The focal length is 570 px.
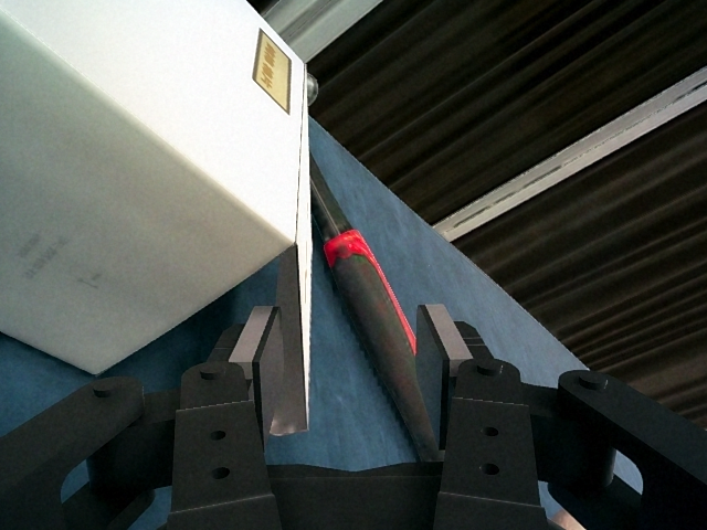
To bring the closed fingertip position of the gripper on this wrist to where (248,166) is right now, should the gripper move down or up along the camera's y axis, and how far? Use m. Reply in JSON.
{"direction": "up", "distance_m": 0.045}

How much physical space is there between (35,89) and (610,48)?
2.143 ft

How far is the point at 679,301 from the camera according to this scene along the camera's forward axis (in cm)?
83.8

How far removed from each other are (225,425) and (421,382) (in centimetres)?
7.5

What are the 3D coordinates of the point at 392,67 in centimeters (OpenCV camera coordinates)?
(3.8, -19.1, 54.9)

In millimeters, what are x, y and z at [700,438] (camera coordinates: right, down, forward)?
(55, 27, 90)

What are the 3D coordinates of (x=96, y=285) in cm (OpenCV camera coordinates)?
(-6.2, 0.5, 13.8)

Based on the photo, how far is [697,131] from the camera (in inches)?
29.43

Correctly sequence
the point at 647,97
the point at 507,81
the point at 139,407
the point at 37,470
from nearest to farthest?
the point at 37,470
the point at 139,407
the point at 507,81
the point at 647,97

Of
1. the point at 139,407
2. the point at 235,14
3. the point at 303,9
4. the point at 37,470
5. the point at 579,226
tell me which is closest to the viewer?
the point at 37,470

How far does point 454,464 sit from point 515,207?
810mm

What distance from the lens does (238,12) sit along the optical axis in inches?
6.95

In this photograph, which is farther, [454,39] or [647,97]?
[647,97]

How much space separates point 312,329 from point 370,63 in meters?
0.34

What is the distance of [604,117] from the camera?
747 millimetres

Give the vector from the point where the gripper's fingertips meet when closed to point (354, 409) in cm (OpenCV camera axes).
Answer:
(0.1, 4.9, 12.6)

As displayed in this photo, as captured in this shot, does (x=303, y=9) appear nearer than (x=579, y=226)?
Yes

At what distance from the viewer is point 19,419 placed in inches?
5.83

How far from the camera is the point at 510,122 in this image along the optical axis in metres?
0.69

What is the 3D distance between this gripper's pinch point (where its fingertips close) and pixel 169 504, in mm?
77

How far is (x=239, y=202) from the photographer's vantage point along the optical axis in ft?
0.41

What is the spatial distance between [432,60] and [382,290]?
0.33m

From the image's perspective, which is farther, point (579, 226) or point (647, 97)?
point (579, 226)

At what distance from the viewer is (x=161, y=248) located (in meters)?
0.13

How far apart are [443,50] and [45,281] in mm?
490

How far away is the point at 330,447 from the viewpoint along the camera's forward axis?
9.80 inches

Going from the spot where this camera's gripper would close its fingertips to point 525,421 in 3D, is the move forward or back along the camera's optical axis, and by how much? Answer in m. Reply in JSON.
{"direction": "back", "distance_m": 0.067}
